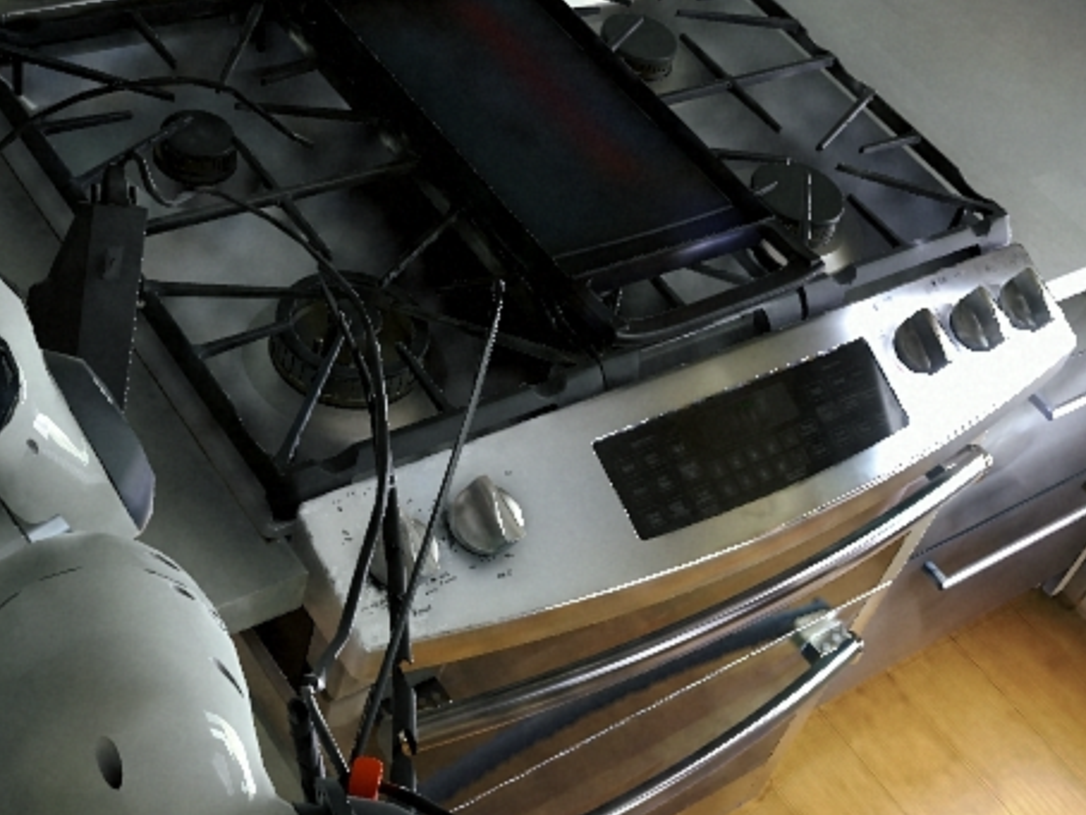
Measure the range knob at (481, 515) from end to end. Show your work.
Physical size ≈ 5.3 cm
Edge pixels: (459, 493), (511, 546)
Apparent size = √((511 − 459)² + (546 − 493)²) = 74 px
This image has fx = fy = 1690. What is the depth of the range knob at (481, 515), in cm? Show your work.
Distance from the camera = focal length × physical size / apparent size = 1690 × 5.3 / 74 = 121.0 cm
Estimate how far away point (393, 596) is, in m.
0.98
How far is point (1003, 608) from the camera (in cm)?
254.6
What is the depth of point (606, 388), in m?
1.28
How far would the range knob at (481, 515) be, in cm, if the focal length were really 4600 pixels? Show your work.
Distance from the camera = focal length × physical size / apparent size = 4600 × 5.3 / 74 = 329.5 cm
